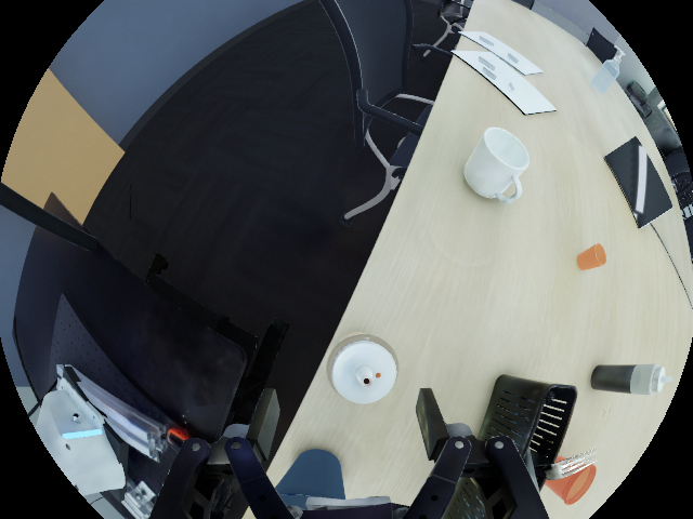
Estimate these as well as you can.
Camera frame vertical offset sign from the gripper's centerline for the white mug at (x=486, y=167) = Up
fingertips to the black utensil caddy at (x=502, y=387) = 24 centimeters
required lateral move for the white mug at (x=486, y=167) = Right
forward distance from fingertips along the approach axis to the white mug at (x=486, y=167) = 20 centimeters
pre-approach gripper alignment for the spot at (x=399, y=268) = 7 centimeters to the right, 2 centimeters up
